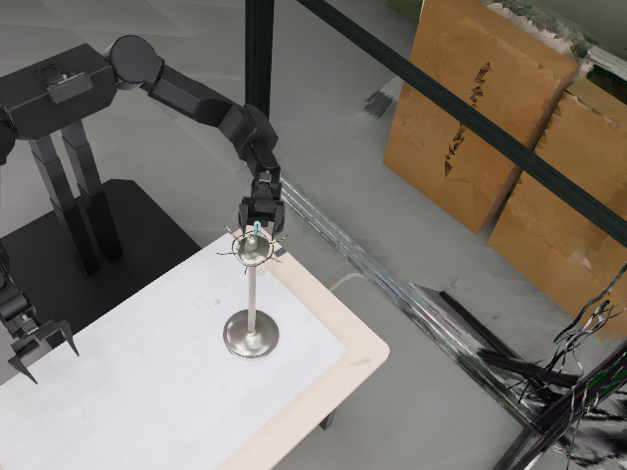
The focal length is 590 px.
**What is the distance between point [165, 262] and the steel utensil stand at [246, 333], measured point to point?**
That's roughly 0.70 m.

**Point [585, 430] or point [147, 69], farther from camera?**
Point [585, 430].

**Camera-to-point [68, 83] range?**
Roughly 1.31 m.

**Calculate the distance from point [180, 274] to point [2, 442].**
roughly 0.59 m

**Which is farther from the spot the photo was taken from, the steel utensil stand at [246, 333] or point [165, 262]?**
Point [165, 262] is the farther one.

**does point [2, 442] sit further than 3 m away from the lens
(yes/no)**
no

